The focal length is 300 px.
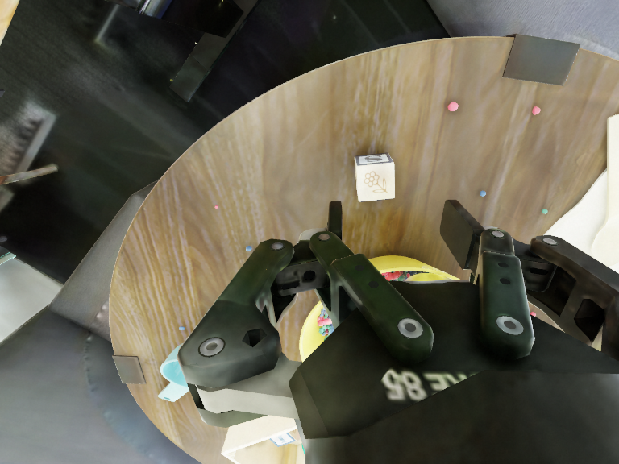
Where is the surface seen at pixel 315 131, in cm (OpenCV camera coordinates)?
(0.8, -8.2, 24.3)

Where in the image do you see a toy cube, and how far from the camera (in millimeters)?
(371,175), 225 millimeters

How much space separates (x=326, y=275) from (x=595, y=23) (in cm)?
112.2

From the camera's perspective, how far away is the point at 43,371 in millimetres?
1180

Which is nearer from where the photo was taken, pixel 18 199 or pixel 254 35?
pixel 254 35

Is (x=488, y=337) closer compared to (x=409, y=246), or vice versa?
(x=488, y=337)

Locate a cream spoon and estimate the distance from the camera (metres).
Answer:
(618, 244), 0.253 metres

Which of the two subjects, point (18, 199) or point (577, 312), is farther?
point (18, 199)

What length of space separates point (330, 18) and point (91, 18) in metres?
0.828

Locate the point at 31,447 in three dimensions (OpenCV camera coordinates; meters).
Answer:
(-0.859, 0.683, 1.079)

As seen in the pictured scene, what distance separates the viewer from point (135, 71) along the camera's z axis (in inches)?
47.76

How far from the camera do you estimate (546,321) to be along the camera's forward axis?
1.036ft

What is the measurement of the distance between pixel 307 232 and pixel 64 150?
1627 mm

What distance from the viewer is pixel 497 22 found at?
0.735 metres

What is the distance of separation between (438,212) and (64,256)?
1.893m

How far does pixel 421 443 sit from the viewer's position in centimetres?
3.8

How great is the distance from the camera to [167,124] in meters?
1.292

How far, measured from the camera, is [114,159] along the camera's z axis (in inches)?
54.43

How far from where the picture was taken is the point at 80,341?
4.277 feet
